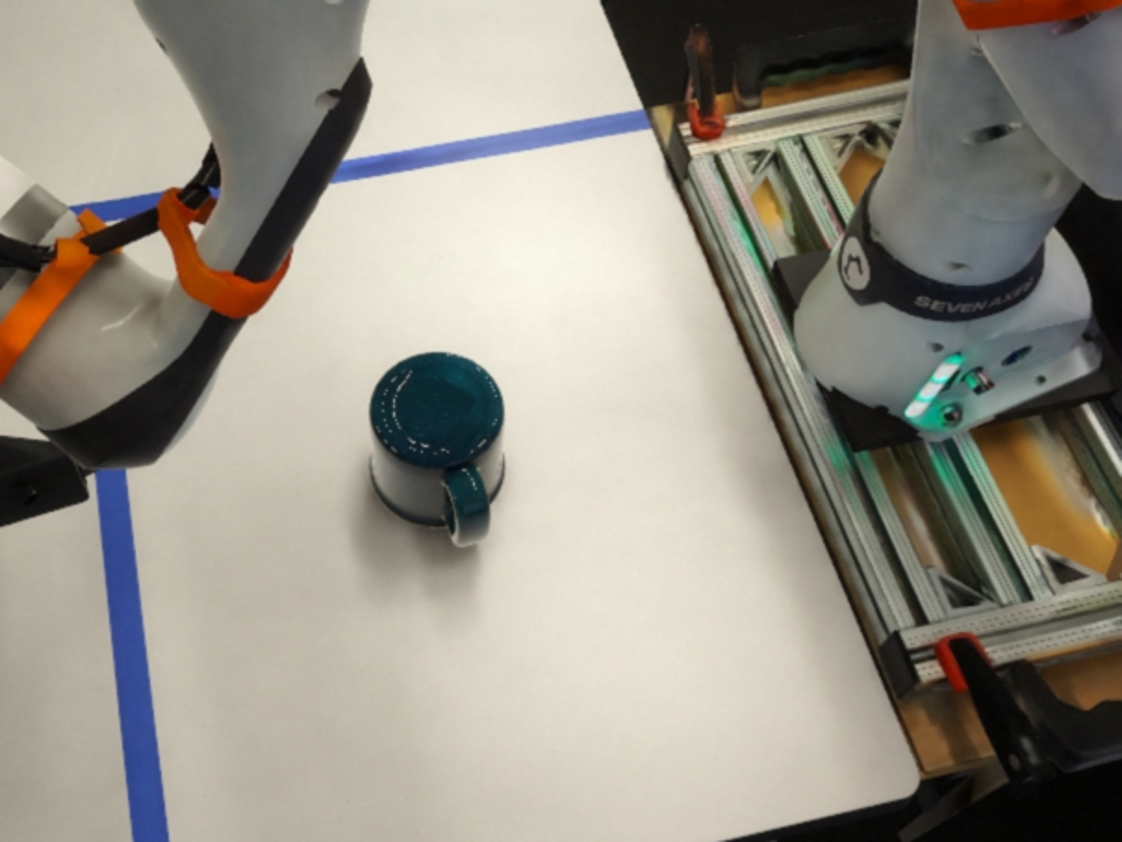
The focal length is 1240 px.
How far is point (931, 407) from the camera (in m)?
0.90
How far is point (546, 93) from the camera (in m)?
1.13
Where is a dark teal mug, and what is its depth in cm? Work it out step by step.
Position in the image: (453, 395)
Edges: (437, 352), (437, 528)
Size in the image = 528 - 352 = 176 px
Physical size ≈ 13.2 cm
Distance = focal length · physical size / size in the image = 1240 · 13.2 / 176 = 93.0 cm
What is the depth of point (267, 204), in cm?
52.4
